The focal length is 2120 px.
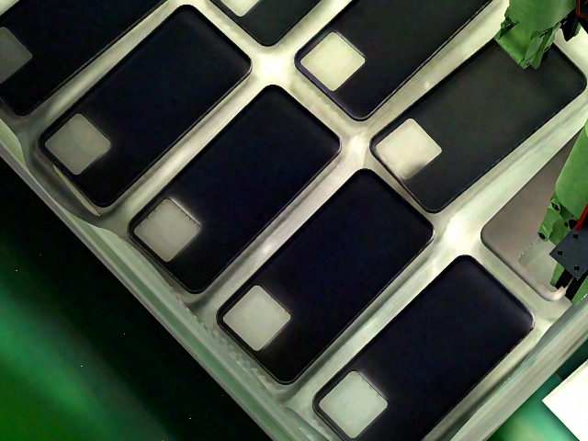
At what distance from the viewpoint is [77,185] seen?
1654 mm

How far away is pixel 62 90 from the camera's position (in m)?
1.680

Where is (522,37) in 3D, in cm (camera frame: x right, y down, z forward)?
(17.3, -13.9, 160.5)

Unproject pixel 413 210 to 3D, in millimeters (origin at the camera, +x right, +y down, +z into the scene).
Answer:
(93, -7, 1642)

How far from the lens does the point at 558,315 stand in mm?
1614

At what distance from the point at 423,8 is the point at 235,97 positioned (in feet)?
0.544

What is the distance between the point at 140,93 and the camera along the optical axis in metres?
1.685

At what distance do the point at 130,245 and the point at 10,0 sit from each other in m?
0.228

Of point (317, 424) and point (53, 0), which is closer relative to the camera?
point (317, 424)

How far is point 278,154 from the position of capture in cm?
166.4

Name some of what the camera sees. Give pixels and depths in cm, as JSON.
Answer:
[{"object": "dark grey phone case", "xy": [491, 107], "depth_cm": 166.5}]

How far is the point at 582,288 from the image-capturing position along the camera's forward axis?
158.0 cm

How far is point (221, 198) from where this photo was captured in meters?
1.653

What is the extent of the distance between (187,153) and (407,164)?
0.173 metres

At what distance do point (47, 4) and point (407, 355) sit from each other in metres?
0.407

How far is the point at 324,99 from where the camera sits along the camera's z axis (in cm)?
167.3
